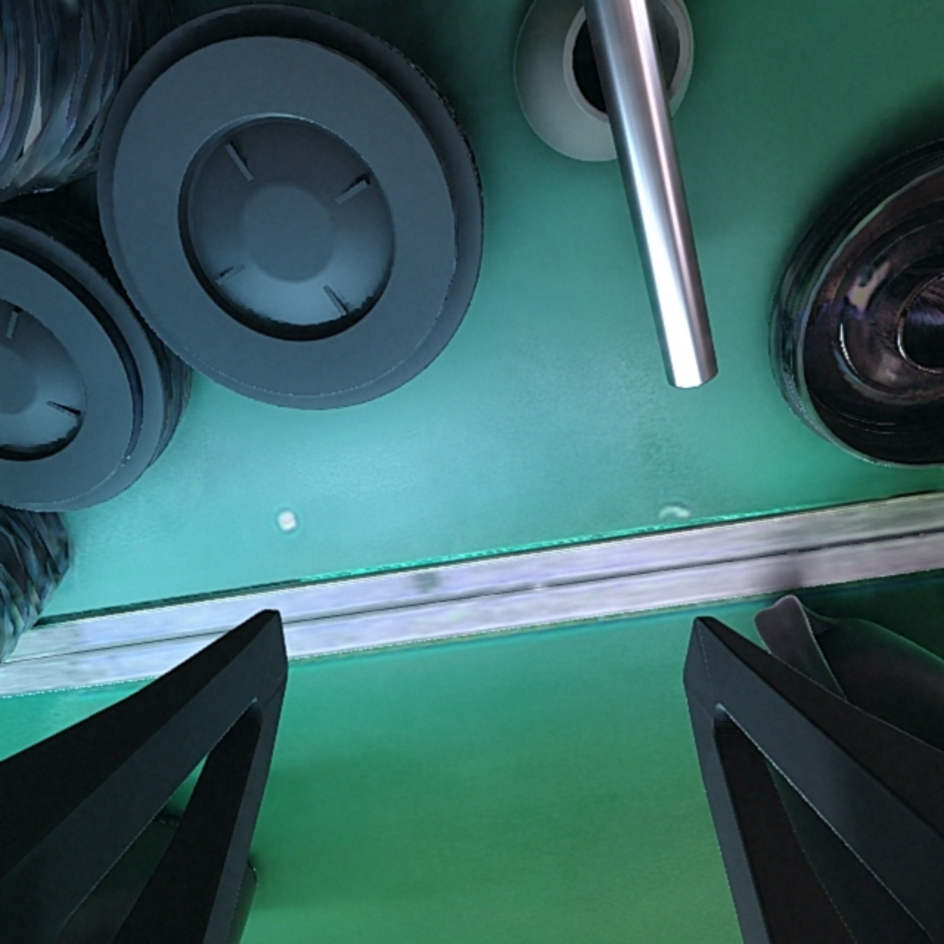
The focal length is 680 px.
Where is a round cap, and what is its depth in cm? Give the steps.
Position in the image: (317, 146)
Opposite edges: (159, 336), (420, 75)
Size in pixels = √((420 - 159)² + (336 - 75)²) = 369 px
Physical size ≈ 12.1 cm
Distance from the camera = focal length × physical size / size in pixels = 680 × 12.1 / 369 = 22.3 cm
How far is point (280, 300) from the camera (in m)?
0.235
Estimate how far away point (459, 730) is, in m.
0.415
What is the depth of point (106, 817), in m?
0.063
